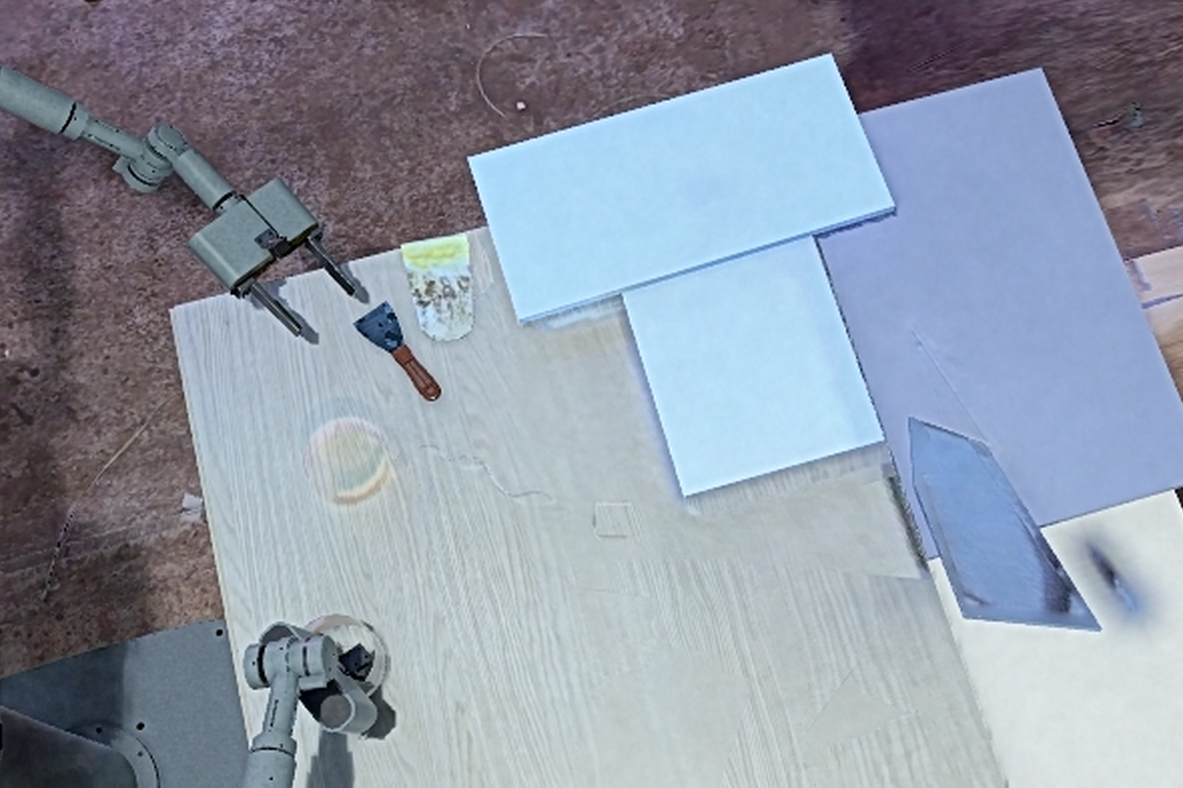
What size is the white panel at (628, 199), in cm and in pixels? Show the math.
True size ≈ 58.7 cm
Opposite edges: (493, 241), (861, 129)
Size in pixels = √((861 − 493)² + (241 − 129)²) = 385 px
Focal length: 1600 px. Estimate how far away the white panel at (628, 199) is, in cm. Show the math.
Distance = focal length × true size / size in pixels = 1600 × 58.7 / 385 = 243.9 cm
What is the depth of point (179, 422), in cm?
345.3
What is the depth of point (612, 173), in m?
2.439
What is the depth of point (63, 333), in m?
3.526
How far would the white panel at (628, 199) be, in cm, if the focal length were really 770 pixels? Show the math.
Distance = focal length × true size / size in pixels = 770 × 58.7 / 385 = 117.4 cm
